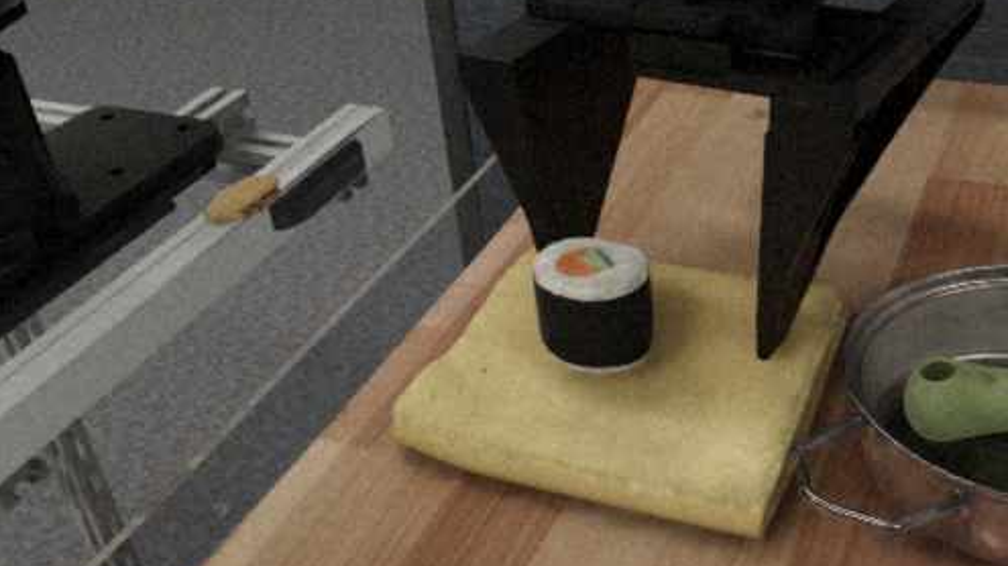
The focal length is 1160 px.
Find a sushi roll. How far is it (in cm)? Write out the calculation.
Pixel: (593, 292)
Opposite edges: (592, 238), (592, 374)
Apparent size = 374 - 238 = 136 px
True size: about 3.8 cm
Distance from the camera = focal length * true size / apparent size = 1160 * 3.8 / 136 = 32.4 cm
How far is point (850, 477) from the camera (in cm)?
29.8
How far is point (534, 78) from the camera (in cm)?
32.6
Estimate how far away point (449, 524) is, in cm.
29.3
